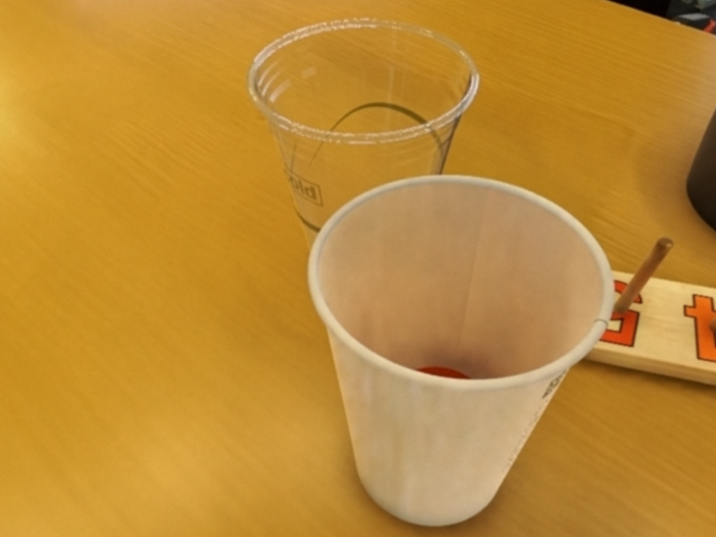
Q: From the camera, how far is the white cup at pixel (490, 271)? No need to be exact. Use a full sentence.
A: The white cup at pixel (490, 271) has a depth from the camera of 25 centimetres.
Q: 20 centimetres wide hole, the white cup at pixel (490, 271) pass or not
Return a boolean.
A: True
